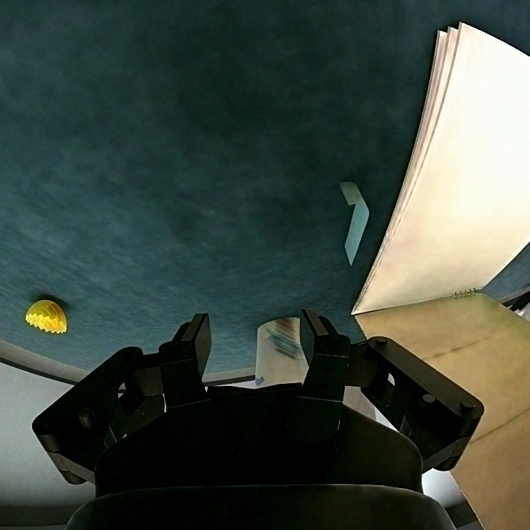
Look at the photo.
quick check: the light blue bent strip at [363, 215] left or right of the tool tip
right

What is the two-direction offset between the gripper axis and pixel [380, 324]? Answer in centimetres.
14.0 cm right and 5.5 cm down

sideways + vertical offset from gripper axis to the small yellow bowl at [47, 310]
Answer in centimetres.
20.0 cm left and 1.7 cm down

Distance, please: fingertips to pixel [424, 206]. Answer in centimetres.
approximately 13.6 cm

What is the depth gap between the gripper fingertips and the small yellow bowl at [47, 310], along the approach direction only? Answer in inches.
approximately 2.4 in

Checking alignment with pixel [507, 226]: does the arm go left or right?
right

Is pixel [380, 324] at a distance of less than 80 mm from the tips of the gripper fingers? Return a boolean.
false

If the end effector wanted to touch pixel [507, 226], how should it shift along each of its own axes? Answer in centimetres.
24.0 cm right, 6.7 cm up and 4.4 cm forward

